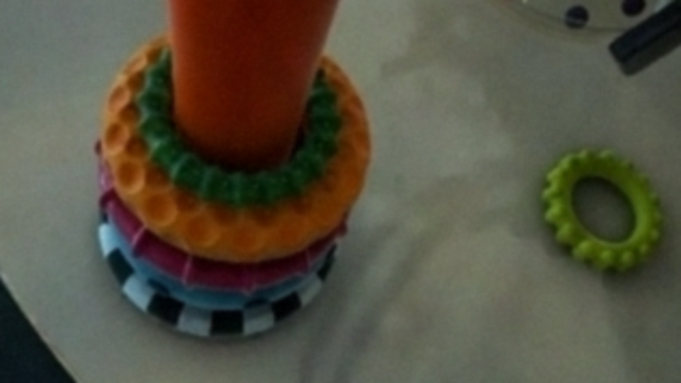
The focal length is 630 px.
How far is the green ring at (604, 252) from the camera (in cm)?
32.5
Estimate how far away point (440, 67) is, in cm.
35.4
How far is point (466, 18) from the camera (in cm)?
37.1
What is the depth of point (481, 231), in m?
0.323
